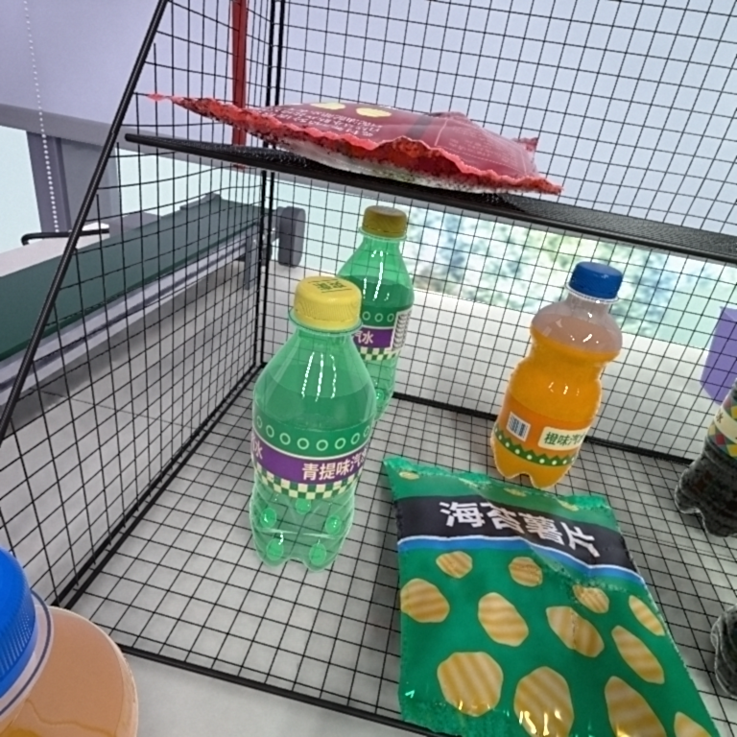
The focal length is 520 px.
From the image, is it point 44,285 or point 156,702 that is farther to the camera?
point 44,285

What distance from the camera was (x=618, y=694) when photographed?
21.2 cm

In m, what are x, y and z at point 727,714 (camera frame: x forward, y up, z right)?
(0.246, -0.165, 0.171)

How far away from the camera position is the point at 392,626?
260mm

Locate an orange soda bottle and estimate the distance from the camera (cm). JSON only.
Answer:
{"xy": [535, 412], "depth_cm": 33.3}

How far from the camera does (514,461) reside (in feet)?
1.161

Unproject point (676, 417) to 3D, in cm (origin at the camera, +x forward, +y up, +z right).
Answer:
(49.7, -4.7, 29.5)

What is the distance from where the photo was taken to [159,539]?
0.932 feet

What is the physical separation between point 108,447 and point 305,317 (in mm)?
206

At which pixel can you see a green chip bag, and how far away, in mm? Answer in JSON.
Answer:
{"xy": [483, 630], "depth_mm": 224}

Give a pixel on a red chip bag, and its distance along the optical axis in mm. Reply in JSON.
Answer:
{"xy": [368, 141], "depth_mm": 177}

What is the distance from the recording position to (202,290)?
59.1 centimetres

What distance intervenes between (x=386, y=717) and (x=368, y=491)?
0.461 ft

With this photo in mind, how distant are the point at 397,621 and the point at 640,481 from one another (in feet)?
0.791

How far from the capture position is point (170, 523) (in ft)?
0.968

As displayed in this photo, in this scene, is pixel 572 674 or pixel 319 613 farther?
pixel 319 613

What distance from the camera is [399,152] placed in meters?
0.187

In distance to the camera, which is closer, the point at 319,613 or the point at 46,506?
the point at 319,613

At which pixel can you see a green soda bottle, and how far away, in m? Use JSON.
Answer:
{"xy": [319, 423], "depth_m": 0.222}

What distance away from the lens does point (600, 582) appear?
0.870 feet

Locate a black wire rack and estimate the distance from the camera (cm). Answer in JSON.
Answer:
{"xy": [614, 222], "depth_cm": 26.6}

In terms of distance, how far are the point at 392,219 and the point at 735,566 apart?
0.315 metres
